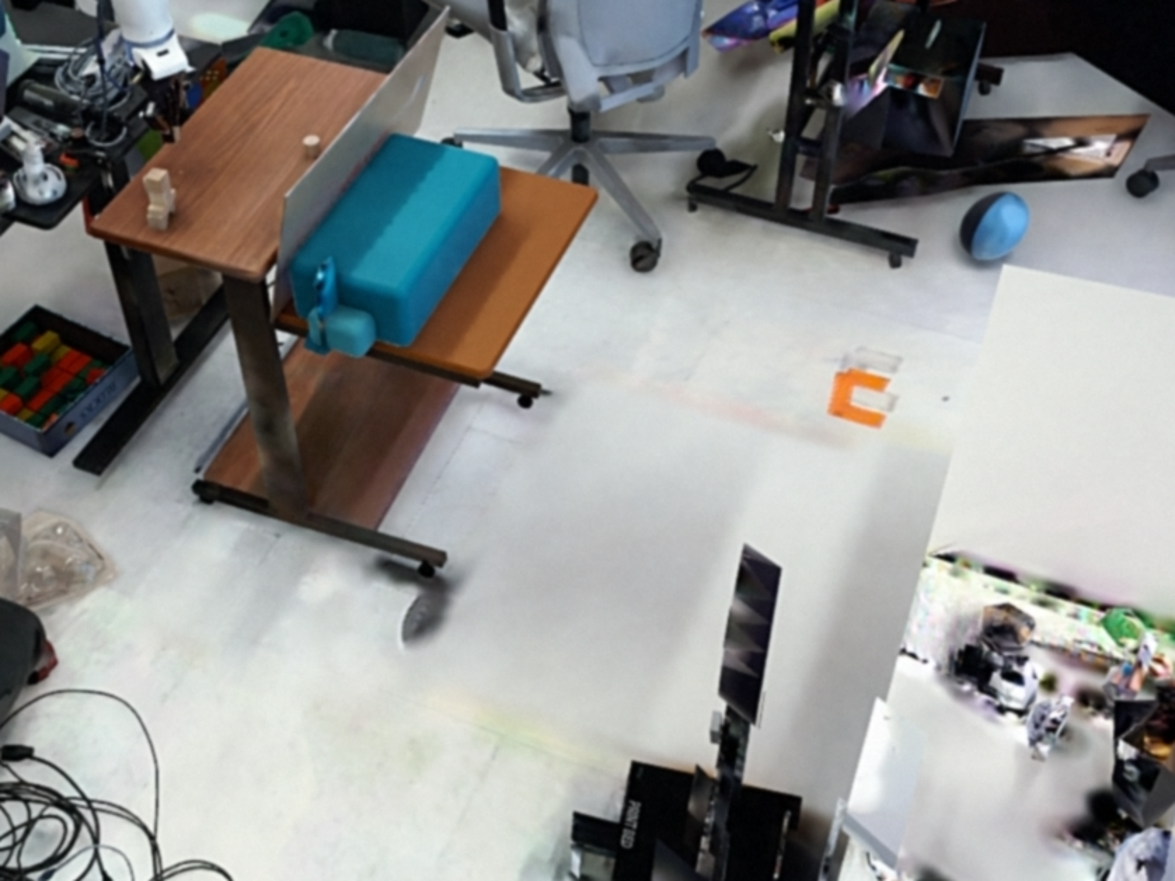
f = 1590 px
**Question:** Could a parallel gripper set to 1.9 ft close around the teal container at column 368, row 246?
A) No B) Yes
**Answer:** B

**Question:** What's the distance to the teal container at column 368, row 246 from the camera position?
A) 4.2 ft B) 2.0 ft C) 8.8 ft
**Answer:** C

